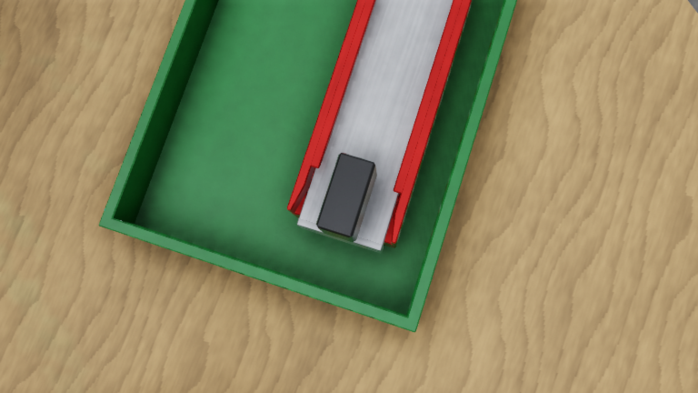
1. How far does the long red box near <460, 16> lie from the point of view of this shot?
Approximately 152 mm.
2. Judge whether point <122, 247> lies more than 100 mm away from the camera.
Yes.
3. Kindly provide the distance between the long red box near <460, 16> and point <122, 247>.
Approximately 110 mm.
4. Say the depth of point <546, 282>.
Approximately 158 mm.
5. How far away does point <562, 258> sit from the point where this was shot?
Approximately 158 mm.
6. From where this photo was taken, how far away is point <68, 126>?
Approximately 175 mm.
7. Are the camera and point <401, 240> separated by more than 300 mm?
No.
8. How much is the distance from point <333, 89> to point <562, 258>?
Approximately 74 mm.
